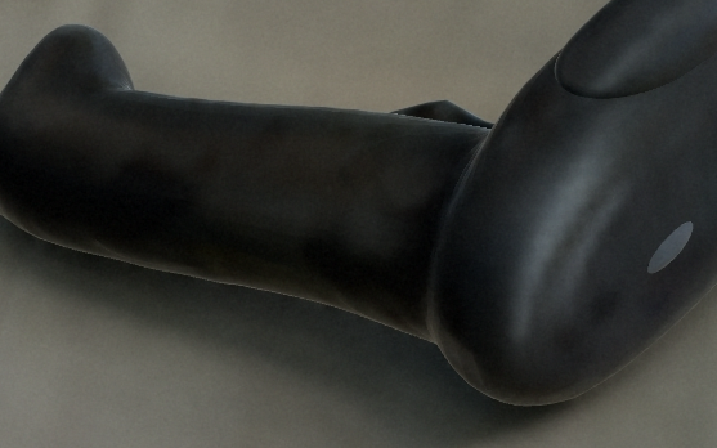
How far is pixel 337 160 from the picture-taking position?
0.573 metres

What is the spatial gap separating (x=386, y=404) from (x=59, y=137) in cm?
8.8

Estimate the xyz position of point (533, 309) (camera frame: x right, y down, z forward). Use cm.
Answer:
(3.2, 1.6, 53.8)

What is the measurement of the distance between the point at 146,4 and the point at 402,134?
0.126m

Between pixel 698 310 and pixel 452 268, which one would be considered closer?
pixel 452 268

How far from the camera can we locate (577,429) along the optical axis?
0.567 meters

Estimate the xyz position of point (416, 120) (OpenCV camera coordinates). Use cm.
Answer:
(1.1, -2.1, 57.8)

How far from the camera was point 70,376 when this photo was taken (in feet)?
1.924

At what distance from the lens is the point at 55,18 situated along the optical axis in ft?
2.221

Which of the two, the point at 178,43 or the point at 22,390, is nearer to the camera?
the point at 22,390

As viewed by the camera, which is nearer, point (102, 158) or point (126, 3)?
point (102, 158)

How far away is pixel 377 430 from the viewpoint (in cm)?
57.0

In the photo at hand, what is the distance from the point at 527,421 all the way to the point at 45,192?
0.361 feet

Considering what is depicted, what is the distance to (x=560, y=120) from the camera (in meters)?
0.540

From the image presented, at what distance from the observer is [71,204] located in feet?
1.945

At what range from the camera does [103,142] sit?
59.3 cm

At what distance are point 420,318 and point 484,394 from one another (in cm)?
2.8
